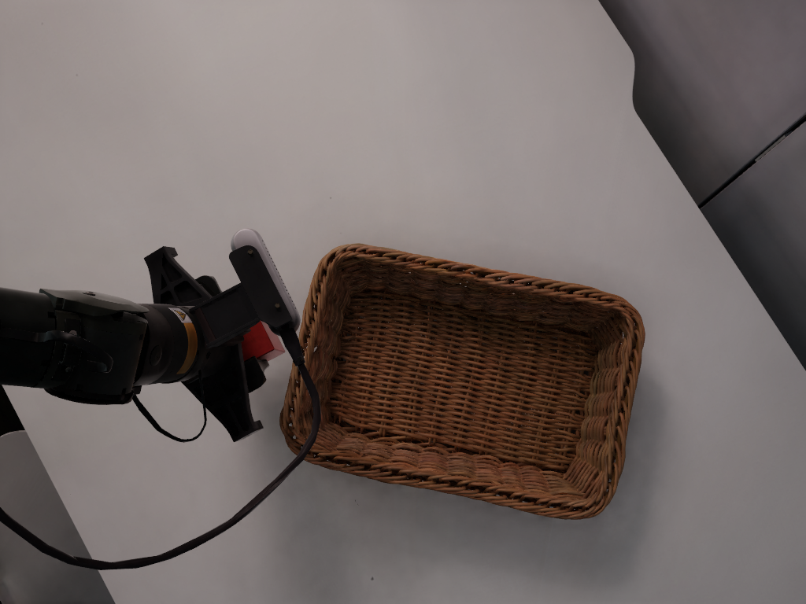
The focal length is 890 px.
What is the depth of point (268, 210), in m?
0.873
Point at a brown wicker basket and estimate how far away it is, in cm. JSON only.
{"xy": [591, 443], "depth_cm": 79.8}
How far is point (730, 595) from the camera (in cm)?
80.6
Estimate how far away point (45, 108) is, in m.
0.898
